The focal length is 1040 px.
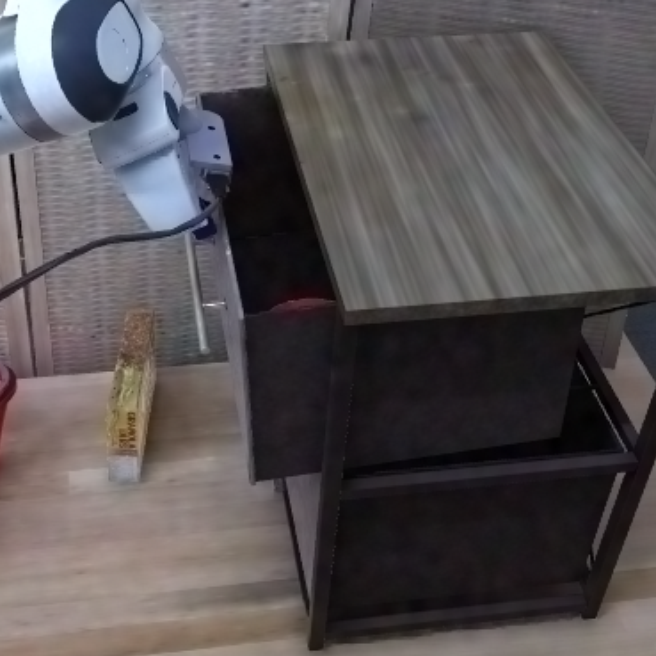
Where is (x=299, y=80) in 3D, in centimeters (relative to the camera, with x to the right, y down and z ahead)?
(-2.7, -24.0, 99.1)

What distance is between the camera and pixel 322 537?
0.96 m

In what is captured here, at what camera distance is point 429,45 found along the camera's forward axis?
1.06 meters

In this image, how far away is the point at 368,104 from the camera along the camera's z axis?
966 mm

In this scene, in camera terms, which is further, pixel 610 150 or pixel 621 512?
pixel 621 512

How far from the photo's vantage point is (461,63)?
1.03 m

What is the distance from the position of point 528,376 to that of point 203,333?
27.7cm

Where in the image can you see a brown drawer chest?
(484, 187)

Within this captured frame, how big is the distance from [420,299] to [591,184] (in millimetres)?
222

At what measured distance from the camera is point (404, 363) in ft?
2.80

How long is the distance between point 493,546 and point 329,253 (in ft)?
1.30

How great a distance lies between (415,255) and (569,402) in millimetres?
355

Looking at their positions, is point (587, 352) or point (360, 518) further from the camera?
point (587, 352)

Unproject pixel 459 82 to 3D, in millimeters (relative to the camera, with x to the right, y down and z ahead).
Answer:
(129, -239, 1006)

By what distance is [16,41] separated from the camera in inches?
25.93

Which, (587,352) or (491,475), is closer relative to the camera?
(491,475)

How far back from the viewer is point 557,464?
0.96 m

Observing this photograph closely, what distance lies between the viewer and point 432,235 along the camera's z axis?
824 millimetres
